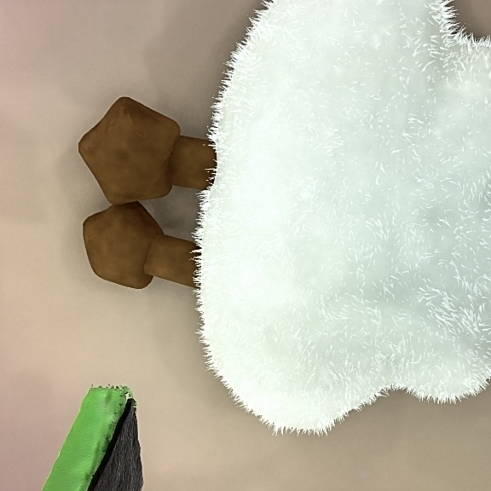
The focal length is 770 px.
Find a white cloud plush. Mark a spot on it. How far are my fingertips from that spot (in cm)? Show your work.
Where the fingertips would meet: pixel (360, 394), depth ≈ 16.0 cm
White cloud plush: pixel (361, 216), depth ≈ 14.0 cm
Forward = object depth − fingertip depth = 14.0 − 16.0 = -2.0 cm
Right of the fingertips ≈ -0.1 cm
Down from the fingertips ≈ -3.6 cm
Straight-line distance = √(forward² + right² + down²) = √((-2.0)² + (-0.1)² + (-3.6)²) = 4.1 cm
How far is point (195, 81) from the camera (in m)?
0.169
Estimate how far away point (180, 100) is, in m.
0.171
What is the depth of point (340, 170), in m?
0.137
